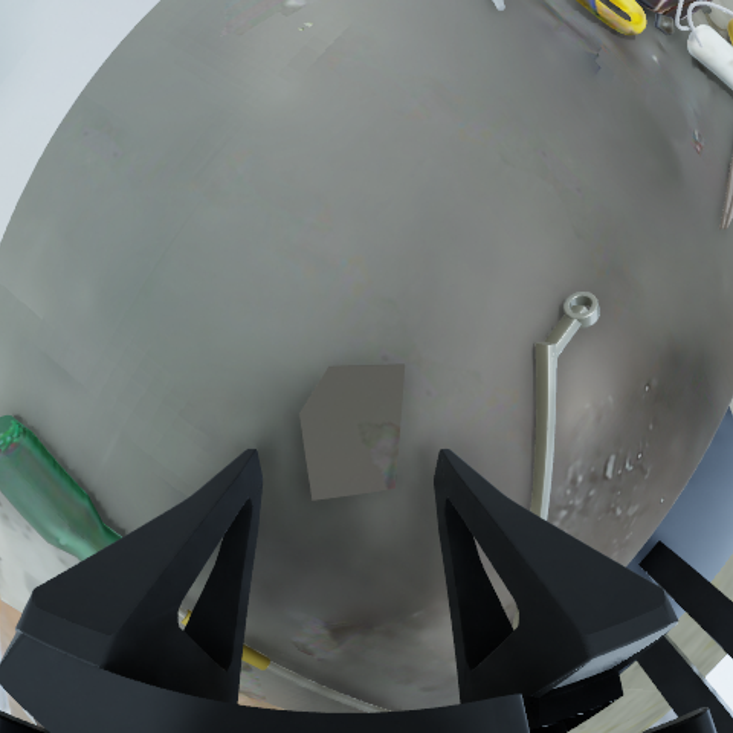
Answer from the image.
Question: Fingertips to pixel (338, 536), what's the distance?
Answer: It measures 2.0 in.

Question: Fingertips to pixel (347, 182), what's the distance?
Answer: It measures 3.7 in.

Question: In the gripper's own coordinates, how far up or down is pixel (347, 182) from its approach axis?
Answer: The gripper's vertical error to pixel (347, 182), expressed in its own frame, is 3.0 in up.

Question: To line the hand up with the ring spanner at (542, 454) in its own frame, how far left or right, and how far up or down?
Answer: Move 2.9 in right and 0.5 in down.

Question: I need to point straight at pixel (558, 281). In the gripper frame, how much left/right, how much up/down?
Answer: It's 3.2 in right and 1.8 in up in the gripper's frame.

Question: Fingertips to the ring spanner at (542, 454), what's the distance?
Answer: It measures 3.0 in.

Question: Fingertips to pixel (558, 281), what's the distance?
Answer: It measures 4.0 in.

